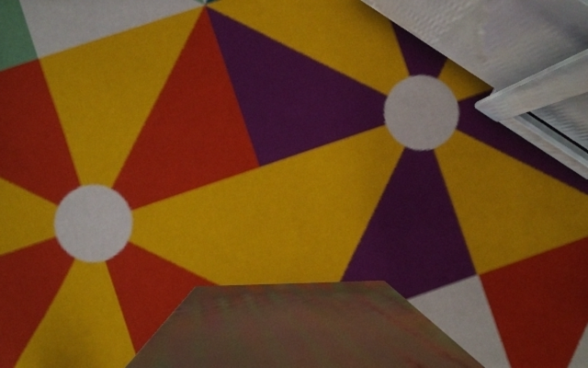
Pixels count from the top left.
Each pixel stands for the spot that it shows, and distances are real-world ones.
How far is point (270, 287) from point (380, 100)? 0.138 meters
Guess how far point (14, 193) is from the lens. 0.210 meters
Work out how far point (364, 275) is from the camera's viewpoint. 0.213 meters
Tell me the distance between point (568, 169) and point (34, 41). 0.303 meters
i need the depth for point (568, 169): 0.217 meters
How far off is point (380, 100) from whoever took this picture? 0.216 meters
